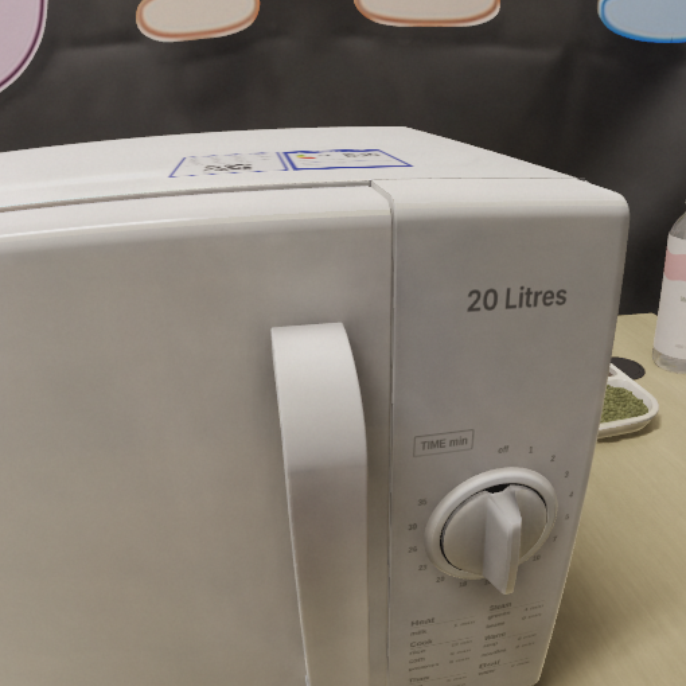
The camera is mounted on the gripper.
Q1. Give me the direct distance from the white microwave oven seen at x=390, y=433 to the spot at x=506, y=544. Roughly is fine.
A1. 5 cm

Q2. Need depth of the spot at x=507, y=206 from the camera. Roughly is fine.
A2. Estimated at 17 cm.

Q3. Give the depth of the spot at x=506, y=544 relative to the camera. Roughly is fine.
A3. The camera is 20 cm from the spot at x=506, y=544.

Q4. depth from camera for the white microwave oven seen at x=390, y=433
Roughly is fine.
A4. The depth is 20 cm.

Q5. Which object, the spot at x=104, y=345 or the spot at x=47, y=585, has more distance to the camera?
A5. The spot at x=47, y=585 is farther.

